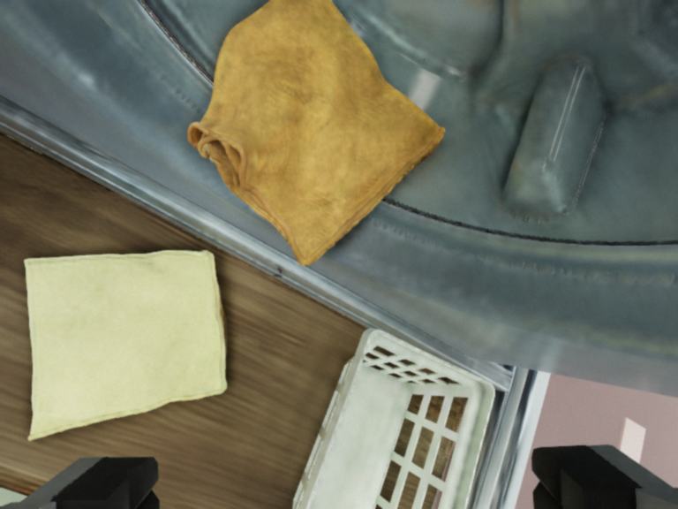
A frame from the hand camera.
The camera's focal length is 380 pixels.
[request] Compute the depth of the yellow cloth at (131,345) in camera coordinates. Answer in mm.
[reply] 230 millimeters
[request] Compared to the orange cloth at (286,94), how much farther from the lens is the white plastic basket at (347,474) in mm?
[reply] 116 millimeters
[request] Estimate the distance from the camera to pixel (474,466). Answer in mm.
[reply] 243 millimeters
[request] what is distance of pixel (465,71) to the camera
Answer in mm.
[reply] 207 millimeters
